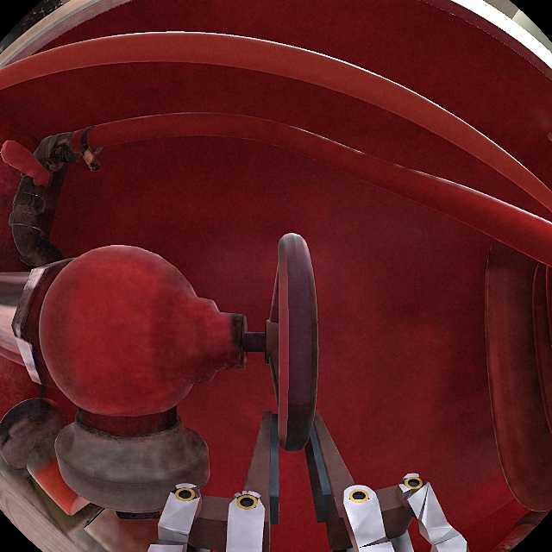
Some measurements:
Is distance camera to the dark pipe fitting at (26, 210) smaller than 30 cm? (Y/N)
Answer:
Y.
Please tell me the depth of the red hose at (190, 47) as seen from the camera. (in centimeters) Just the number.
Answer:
8.9
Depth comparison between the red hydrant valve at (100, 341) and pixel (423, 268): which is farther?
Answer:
pixel (423, 268)
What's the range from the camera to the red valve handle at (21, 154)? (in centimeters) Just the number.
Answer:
10.5
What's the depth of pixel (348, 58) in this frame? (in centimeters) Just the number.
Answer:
16.2
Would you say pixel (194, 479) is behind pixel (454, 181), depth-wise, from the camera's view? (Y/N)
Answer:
N.
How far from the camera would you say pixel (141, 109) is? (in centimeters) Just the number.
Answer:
21.7
